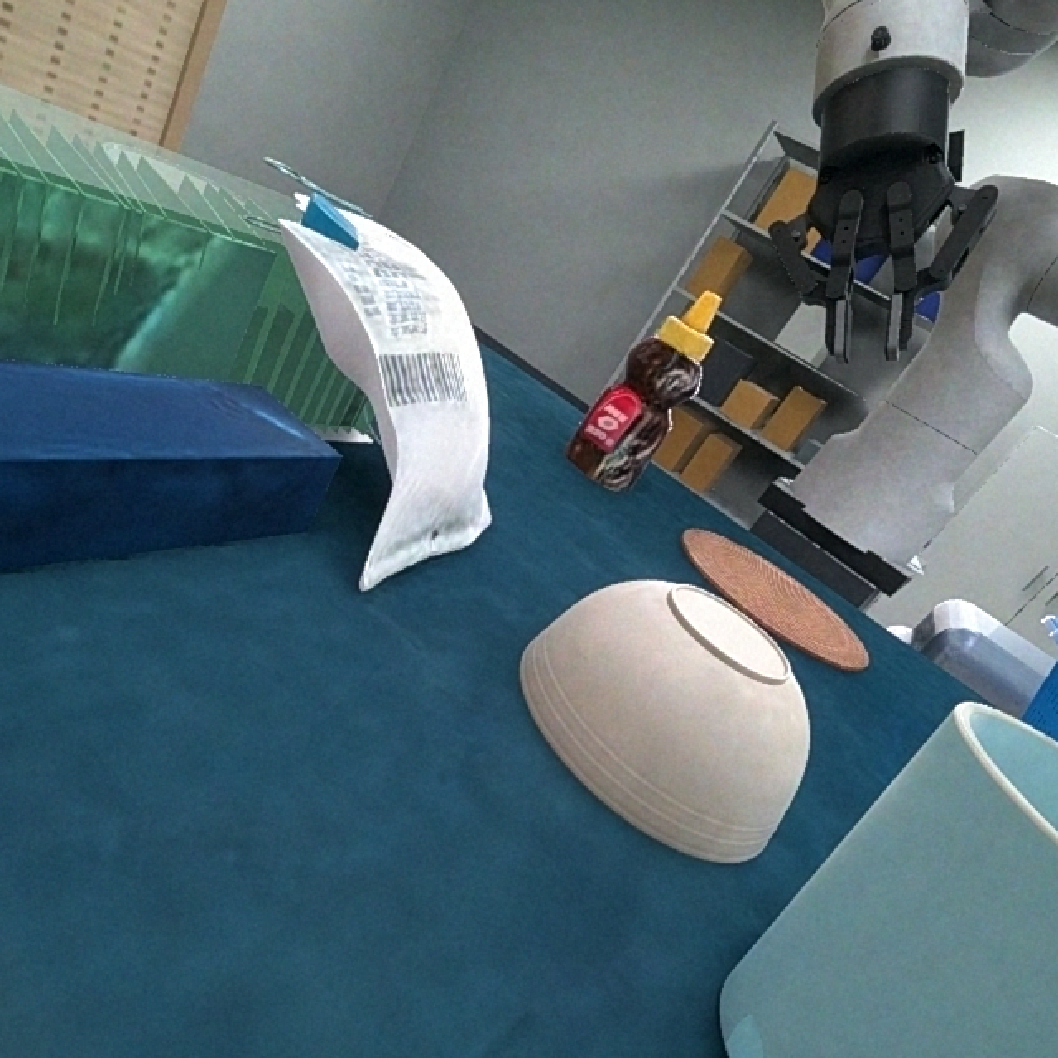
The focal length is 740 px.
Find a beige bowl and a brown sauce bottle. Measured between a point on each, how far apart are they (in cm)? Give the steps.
Beige bowl: pixel (714, 767), depth ≈ 24.4 cm
Brown sauce bottle: pixel (610, 449), depth ≈ 57.3 cm
Offset across the image ≈ 14.5 cm
Depth offset = 57.3 - 24.4 = 32.9 cm
Straight-line distance = √(offset across the image² + depth offset²) = √(14.5² + 32.9²) = 36.0 cm
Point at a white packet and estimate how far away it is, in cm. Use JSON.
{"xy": [432, 504], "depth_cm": 31.2}
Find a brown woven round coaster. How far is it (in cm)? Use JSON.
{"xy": [788, 616], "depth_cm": 52.2}
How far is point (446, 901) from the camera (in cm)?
18.8
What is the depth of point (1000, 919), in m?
0.140
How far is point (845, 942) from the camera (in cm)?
16.7
